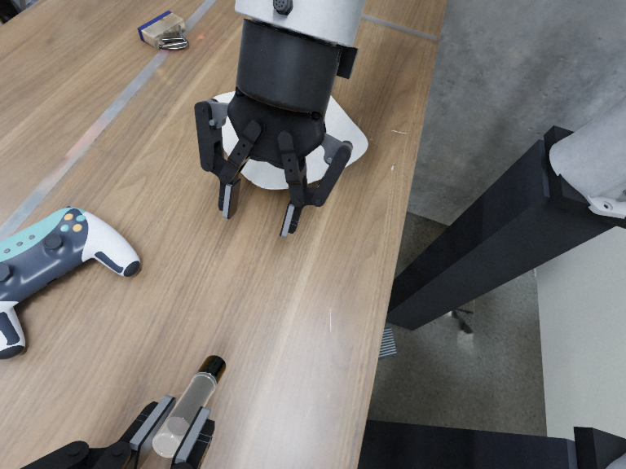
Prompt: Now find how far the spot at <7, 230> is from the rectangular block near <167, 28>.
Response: 41.9 cm

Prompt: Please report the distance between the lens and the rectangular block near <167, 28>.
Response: 57.6 cm

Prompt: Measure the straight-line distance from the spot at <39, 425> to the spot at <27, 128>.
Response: 39.4 cm

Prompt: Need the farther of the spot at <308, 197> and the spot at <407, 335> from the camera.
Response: the spot at <407, 335>

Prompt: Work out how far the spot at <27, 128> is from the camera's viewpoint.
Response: 46.2 cm

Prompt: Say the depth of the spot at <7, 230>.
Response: 39.0 cm

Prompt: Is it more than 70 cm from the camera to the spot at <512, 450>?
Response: no

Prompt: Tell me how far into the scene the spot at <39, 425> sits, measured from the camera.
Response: 30.8 cm

